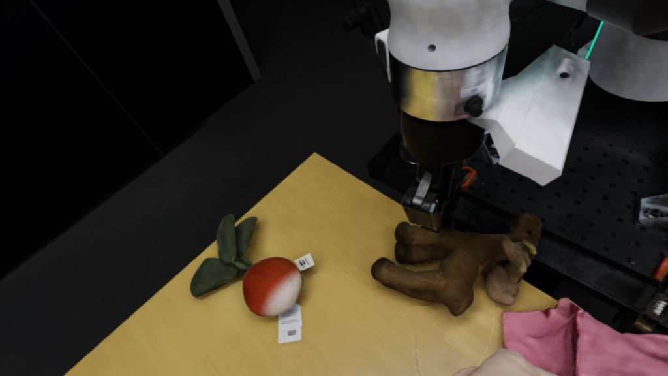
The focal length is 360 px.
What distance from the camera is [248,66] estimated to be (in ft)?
6.998

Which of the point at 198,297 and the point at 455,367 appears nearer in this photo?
the point at 455,367

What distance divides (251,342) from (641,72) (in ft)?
2.126

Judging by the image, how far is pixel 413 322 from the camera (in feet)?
1.544

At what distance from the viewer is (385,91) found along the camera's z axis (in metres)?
1.902

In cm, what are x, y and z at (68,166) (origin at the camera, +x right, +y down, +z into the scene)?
(-122.4, -10.1, 167.8)

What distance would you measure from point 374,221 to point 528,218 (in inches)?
8.45

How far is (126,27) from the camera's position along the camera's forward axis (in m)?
1.598

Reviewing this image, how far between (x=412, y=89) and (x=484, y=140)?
0.350 meters

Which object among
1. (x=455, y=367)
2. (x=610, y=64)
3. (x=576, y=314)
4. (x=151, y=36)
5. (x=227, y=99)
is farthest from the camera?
(x=227, y=99)

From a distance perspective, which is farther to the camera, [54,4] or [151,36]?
[151,36]

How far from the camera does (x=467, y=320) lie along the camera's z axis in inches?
18.03

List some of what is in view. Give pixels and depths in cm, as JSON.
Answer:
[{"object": "red toy vegetable", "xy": [271, 293], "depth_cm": 47.3}, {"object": "brown moose", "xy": [469, 260], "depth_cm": 44.2}]

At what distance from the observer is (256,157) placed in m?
1.805

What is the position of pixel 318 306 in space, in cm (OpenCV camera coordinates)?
(-2.2, 16.6, 51.0)

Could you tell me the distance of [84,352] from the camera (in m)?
1.358

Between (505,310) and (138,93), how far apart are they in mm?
1847

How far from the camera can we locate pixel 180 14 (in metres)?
1.736
